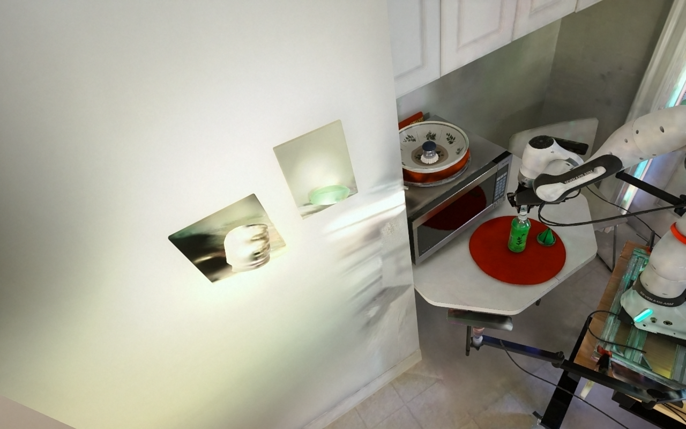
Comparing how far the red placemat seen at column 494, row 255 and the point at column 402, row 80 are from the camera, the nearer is the point at column 402, row 80.
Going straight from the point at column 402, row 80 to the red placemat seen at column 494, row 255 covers 0.8 m.
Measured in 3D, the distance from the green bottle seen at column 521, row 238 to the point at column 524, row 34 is 0.8 m.
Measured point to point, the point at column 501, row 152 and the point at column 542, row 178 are 0.5 m apart.
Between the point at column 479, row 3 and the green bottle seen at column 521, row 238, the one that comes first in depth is the point at column 479, row 3.
